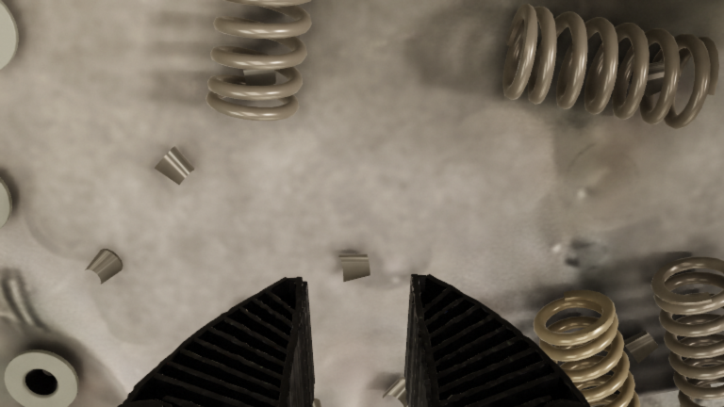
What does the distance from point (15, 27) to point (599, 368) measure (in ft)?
0.66

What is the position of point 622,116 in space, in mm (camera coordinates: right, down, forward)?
(72, -24, 208)

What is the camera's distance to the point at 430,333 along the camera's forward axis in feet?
0.45

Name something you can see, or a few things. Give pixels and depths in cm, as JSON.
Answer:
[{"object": "grey spring retainer", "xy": [44, 387], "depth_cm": 26.4}, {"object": "valve spring", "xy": [232, 56], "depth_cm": 19.7}, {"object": "small bent metal clip", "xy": [354, 268], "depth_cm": 24.7}]

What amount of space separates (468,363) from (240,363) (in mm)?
39

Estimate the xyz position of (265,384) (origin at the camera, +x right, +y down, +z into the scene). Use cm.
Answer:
(-1.6, 3.0, 12.4)

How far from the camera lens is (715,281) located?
24.2 centimetres

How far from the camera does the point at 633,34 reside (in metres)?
0.20

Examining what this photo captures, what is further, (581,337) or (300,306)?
(581,337)

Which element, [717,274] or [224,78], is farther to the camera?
[717,274]

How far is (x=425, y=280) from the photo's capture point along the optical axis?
156 millimetres

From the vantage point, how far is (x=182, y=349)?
13.3 centimetres

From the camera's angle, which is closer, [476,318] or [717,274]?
[476,318]

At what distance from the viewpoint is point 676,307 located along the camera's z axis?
0.753ft

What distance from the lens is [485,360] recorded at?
132 mm

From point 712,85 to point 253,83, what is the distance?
0.12 metres

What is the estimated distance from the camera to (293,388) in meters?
0.13

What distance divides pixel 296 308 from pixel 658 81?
132 mm
